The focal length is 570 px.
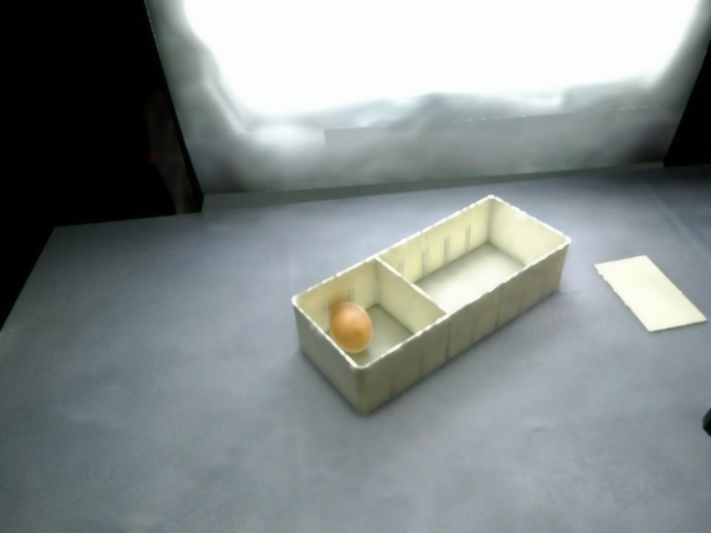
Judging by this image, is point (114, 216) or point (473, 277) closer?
point (473, 277)

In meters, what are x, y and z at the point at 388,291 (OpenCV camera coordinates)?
(0.036, 0.028, 0.618)

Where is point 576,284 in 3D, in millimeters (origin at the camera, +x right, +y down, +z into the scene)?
(256, 21, 659)

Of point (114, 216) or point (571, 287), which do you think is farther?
point (114, 216)

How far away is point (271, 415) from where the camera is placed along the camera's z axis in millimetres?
543

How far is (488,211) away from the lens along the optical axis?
695 mm

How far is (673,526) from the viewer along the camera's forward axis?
0.443m

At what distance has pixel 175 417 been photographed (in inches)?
21.57

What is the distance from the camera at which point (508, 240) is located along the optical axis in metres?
0.693

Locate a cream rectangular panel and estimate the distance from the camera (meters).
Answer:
(644, 303), 0.626 meters

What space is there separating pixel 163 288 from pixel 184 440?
0.229 m

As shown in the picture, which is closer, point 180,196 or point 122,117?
point 122,117

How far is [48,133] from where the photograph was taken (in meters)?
0.951

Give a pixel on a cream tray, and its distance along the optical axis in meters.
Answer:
(472,252), 0.711 meters

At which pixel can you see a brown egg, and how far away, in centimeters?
(353, 319), 57.3 centimeters

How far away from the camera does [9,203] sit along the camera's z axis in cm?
97.4

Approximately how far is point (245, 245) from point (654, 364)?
0.496 metres

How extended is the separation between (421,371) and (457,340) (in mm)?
49

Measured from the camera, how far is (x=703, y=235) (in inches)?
28.14

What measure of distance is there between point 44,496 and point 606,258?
642 millimetres
